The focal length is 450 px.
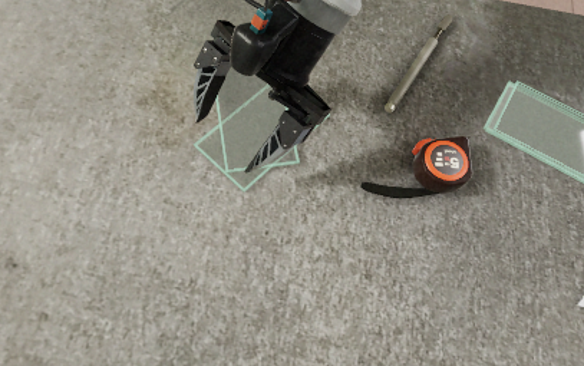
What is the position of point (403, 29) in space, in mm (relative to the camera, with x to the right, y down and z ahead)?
(158, -219, 642)

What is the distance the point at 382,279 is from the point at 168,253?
0.239 metres

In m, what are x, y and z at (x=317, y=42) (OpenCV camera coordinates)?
(0.023, -0.127, 0.403)

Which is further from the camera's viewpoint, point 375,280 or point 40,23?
point 40,23

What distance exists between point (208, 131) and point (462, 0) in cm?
42.7

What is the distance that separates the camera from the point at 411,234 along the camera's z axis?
1.744 feet

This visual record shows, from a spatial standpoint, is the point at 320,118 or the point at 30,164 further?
the point at 30,164

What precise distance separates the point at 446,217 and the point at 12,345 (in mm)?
491

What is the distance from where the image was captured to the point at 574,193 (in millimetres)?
572

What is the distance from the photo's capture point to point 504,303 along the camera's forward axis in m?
0.513

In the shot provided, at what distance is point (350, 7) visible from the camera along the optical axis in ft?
1.262

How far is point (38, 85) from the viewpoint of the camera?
1.820 feet

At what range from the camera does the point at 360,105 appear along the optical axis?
589 mm

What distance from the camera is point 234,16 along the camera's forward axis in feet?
2.044

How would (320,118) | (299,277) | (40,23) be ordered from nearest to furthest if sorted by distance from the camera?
(320,118), (299,277), (40,23)

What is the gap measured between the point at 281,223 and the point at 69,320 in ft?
0.809

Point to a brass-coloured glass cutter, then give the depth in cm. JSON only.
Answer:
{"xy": [429, 42], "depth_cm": 62.1}

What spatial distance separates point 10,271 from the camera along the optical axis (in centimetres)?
47.1
